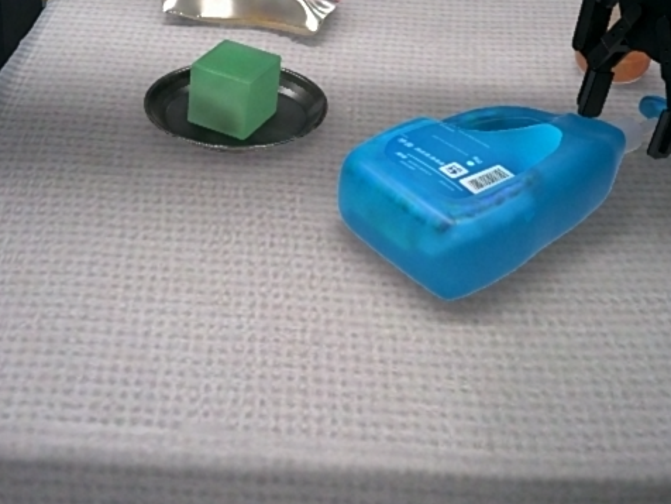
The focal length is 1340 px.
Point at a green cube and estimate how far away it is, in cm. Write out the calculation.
Position in the image: (233, 68)
Endpoints: (220, 132), (246, 45)
Apparent span = sqrt((246 - 220)^2 + (132 - 45)^2) = 91 px
Physical span: about 7.3 cm
Distance = focal length * physical span / apparent span = 1340 * 7.3 / 91 = 107.5 cm
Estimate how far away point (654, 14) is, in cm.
97.6
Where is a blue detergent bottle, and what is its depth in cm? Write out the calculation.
Position in the image: (536, 171)
Endpoints: (344, 222), (614, 181)
Apparent span = sqrt((614 - 344)^2 + (222 - 181)^2) = 273 px
Physical span: about 19.7 cm
Distance = focal length * physical span / apparent span = 1340 * 19.7 / 273 = 96.7 cm
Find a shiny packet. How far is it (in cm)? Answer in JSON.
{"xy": [269, 3], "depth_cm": 119.1}
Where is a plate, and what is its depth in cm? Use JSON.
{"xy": [169, 117], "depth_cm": 105.0}
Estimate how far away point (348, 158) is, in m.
0.911
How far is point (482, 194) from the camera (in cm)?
87.1
